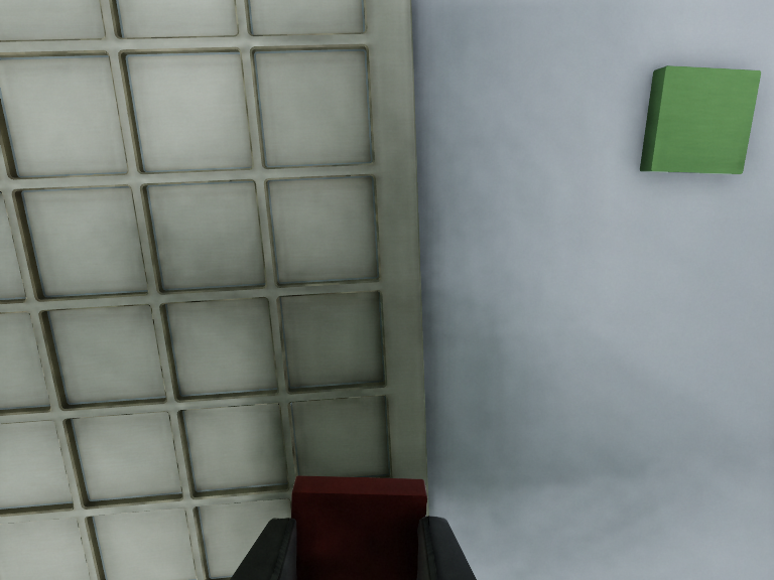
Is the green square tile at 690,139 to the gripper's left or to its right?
right
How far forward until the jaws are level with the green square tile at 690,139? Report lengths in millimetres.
63
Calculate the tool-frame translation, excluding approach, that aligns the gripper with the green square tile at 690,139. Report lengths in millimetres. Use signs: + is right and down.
[83, -63]
